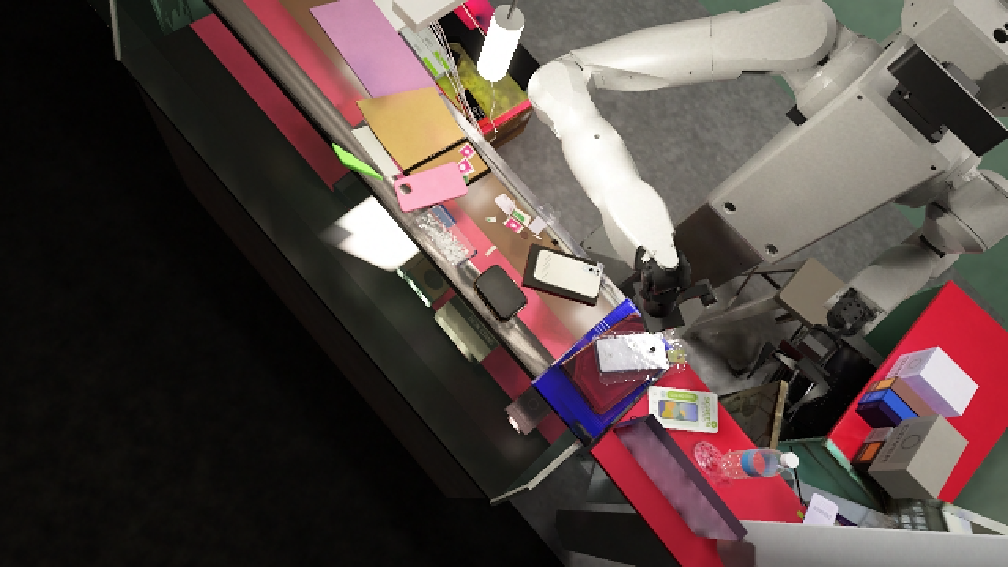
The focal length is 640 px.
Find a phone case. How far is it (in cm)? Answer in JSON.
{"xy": [629, 363], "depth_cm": 132.8}
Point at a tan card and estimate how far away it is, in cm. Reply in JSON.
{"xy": [415, 114], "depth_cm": 143.7}
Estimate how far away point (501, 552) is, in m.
2.223
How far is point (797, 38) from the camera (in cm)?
106.5
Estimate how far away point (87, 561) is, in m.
1.934
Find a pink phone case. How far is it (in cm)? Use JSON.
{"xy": [451, 186], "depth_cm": 139.7}
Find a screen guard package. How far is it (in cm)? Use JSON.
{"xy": [674, 413], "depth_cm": 136.1}
